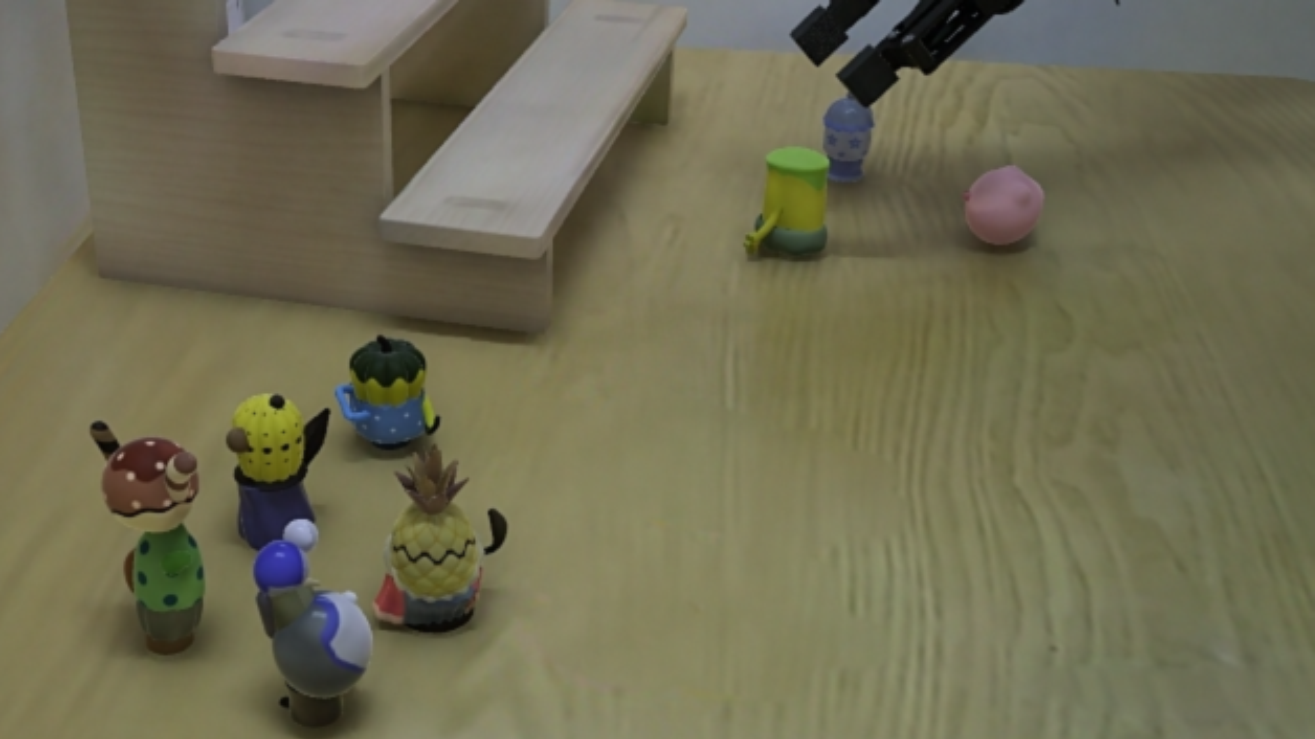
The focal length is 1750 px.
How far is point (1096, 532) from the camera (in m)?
0.586
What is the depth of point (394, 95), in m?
0.939
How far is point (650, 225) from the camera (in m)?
0.799
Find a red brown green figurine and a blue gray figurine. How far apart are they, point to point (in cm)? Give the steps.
Red brown green figurine: pixel (170, 490), depth ≈ 49.1 cm
Blue gray figurine: pixel (306, 633), depth ≈ 47.8 cm
Difference across the image ≈ 5.5 cm
Depth difference = 49.1 − 47.8 = 1.3 cm
Distance = √(difference across the image² + depth difference²) = √(5.5² + 1.3²) = 5.7 cm
